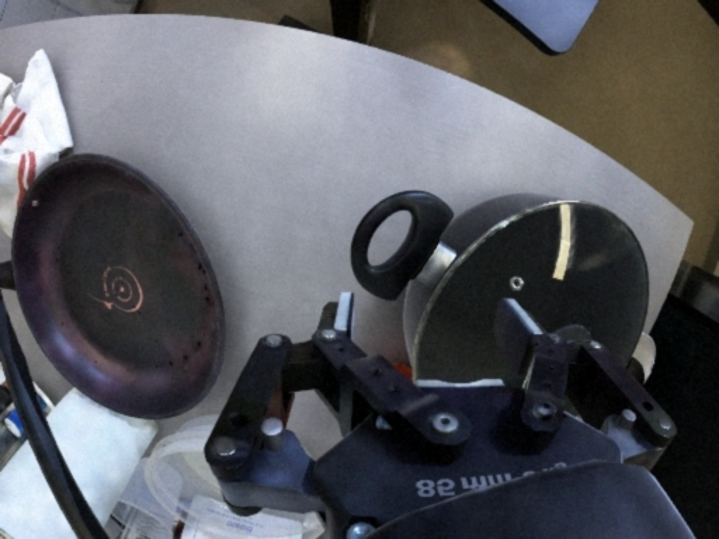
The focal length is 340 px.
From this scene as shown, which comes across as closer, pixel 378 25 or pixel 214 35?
pixel 214 35

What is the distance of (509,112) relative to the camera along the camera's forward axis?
29.3 centimetres

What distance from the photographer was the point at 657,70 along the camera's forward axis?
3.365 ft

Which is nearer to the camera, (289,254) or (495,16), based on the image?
(289,254)

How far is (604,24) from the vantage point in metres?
0.971

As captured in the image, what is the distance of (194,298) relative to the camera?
339 mm

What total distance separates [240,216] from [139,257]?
5.13 inches

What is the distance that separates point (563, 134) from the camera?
30.0 centimetres

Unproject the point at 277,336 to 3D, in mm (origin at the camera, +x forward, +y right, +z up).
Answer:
(113, -28, -23)

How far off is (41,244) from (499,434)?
0.494m

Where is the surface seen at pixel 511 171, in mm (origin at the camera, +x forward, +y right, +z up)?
(313, 155, 99)

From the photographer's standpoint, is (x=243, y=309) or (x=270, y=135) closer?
(x=270, y=135)

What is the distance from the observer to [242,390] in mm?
87

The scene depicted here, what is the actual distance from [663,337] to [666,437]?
56.4 cm

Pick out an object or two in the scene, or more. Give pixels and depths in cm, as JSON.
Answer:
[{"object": "black pot", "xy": [429, 216], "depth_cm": 21.8}, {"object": "dark frying pan", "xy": [145, 282], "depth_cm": 33.0}]

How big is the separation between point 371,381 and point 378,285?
0.476 feet

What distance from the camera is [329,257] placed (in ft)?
1.103

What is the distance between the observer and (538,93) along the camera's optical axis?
3.599 ft
